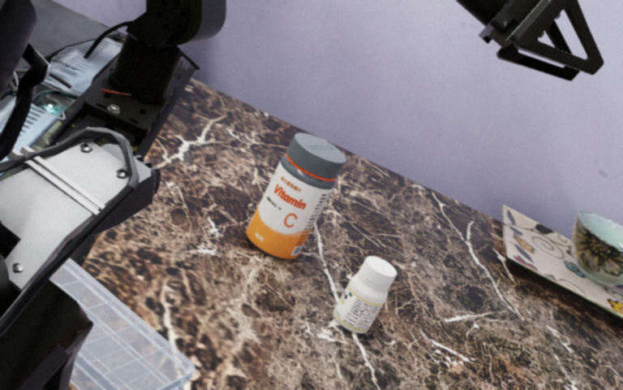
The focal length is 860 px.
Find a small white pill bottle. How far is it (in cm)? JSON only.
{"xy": [355, 313], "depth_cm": 71.0}
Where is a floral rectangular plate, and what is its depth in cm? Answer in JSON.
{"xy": [523, 231], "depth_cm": 114.7}
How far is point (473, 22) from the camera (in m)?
1.14
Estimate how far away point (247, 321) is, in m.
0.66
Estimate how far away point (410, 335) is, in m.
0.76
